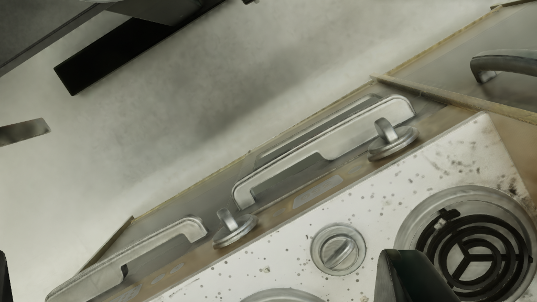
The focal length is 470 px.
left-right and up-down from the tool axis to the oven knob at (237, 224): left: 2.0 centimeters, down: 15.0 centimeters
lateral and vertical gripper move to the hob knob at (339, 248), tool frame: right: 7.7 centimeters, down: 15.2 centimeters
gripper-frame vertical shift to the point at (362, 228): down: 13.7 centimeters
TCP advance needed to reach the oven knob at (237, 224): 38.1 centimeters
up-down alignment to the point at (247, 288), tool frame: down: 20.2 centimeters
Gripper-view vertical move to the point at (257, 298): down
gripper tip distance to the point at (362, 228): 38.2 centimeters
